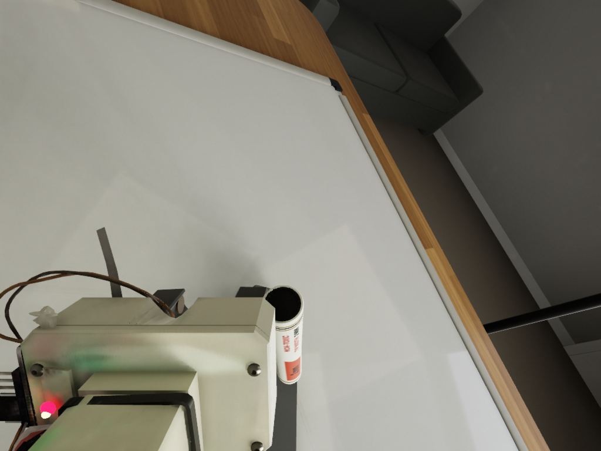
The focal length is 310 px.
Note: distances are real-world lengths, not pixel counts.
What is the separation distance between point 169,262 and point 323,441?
21.1 cm

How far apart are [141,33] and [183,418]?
0.473m

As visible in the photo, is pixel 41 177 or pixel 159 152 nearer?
pixel 41 177

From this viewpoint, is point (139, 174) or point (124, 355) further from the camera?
point (139, 174)

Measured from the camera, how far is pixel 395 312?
16.59 inches

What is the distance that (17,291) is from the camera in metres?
0.115

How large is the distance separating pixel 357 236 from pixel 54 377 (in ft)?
1.289

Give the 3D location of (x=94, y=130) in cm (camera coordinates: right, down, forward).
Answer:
(-19.9, -9.2, 30.3)

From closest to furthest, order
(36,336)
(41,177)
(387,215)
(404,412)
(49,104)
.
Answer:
(36,336) < (41,177) < (49,104) < (404,412) < (387,215)

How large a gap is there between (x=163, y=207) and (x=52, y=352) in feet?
0.743

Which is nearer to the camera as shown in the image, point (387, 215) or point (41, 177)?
point (41, 177)

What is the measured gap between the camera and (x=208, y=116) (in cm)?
40.1

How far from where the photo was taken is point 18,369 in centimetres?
9.9

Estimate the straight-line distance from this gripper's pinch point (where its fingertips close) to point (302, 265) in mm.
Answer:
212

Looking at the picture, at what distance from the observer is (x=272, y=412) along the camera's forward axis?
0.103 meters

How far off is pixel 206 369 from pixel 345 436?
0.264m

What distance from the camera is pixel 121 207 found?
0.282 m

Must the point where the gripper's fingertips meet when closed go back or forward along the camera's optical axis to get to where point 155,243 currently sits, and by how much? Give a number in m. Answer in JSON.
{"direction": "forward", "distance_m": 0.126}

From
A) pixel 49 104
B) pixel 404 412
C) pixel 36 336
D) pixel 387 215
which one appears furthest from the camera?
pixel 387 215

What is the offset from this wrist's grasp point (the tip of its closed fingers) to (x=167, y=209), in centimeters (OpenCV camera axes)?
(-12.7, -5.9, 14.9)

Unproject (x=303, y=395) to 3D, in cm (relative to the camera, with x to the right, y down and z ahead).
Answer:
(0.3, 15.8, 29.3)

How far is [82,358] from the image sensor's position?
0.309ft

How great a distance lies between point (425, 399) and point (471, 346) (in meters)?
0.148

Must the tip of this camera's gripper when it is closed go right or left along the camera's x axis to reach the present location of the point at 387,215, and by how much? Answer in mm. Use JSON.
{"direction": "right", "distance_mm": 147}

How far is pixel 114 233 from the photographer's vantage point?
26.8 cm

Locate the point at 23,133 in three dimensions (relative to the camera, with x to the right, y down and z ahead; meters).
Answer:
(-0.234, -0.078, 0.266)

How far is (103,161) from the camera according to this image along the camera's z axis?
0.293 m
